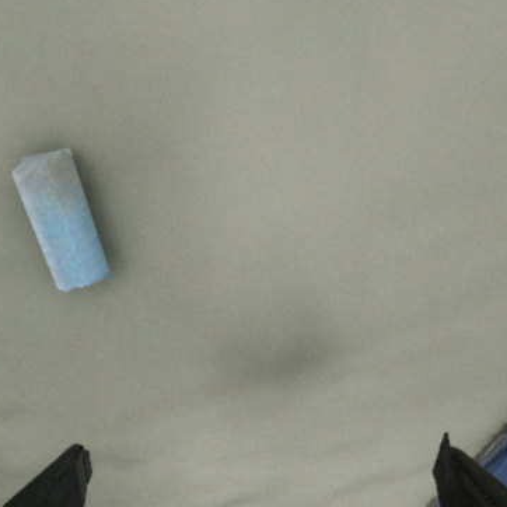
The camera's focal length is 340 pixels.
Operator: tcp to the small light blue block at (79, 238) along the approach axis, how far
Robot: roughly 4.2 centimeters
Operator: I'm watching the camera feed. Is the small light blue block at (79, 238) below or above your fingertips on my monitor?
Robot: above
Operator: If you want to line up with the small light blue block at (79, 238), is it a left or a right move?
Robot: left
